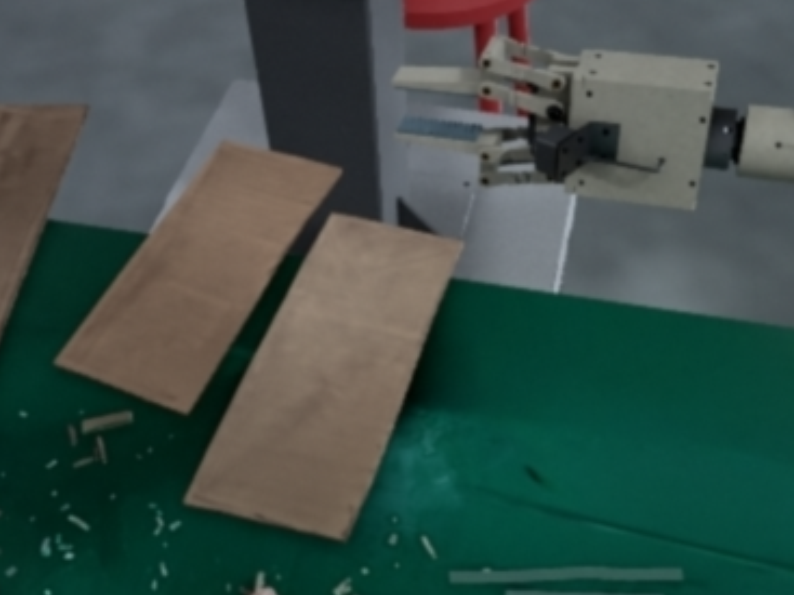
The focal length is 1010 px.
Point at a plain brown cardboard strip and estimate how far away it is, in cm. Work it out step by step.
Position in the image: (303, 416)
Endpoints: (261, 345), (400, 406)
Size in the image = sqrt((400 - 261)^2 + (406 - 345)^2) = 152 px
True size: about 9.4 cm
Distance from the camera = focal length * true size / size in the image = 1010 * 9.4 / 152 = 62.5 cm
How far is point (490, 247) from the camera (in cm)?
120.4
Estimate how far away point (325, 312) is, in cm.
62.2
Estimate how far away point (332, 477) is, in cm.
54.7
